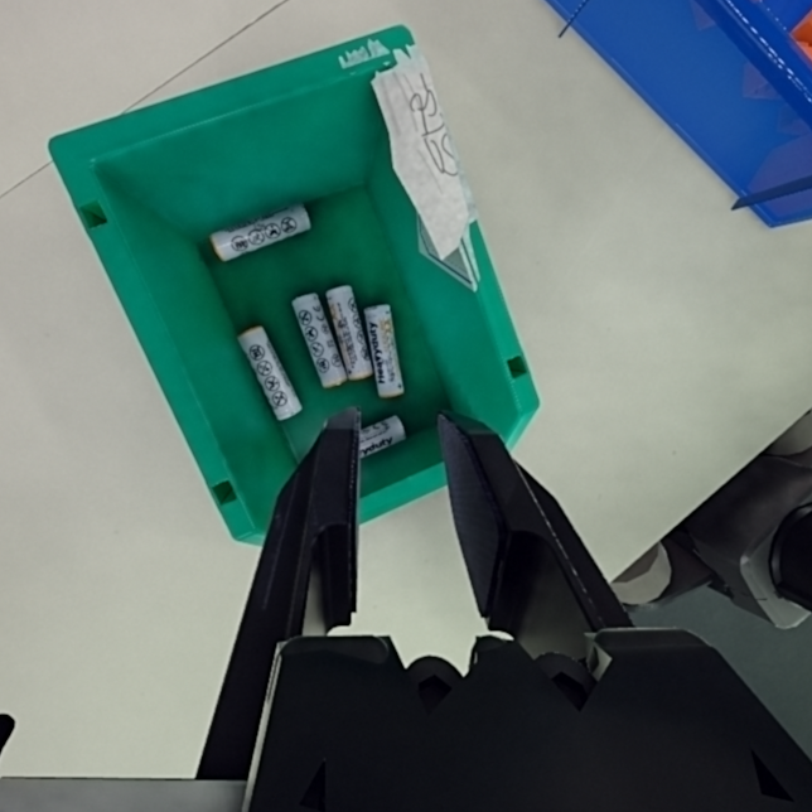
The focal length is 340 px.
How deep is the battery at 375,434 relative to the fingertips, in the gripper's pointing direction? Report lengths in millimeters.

61 millimeters ahead.

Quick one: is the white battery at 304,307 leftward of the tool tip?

yes

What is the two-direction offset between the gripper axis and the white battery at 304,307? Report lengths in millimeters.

Go 42 millimeters to the left and 19 millimeters up.

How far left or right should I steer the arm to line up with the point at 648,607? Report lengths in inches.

About 11 inches to the right, I think.

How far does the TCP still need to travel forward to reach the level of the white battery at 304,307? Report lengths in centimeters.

Around 8 centimeters forward.

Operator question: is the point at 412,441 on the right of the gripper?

yes

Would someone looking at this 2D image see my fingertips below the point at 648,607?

No.

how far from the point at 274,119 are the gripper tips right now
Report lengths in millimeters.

Approximately 111 millimeters.

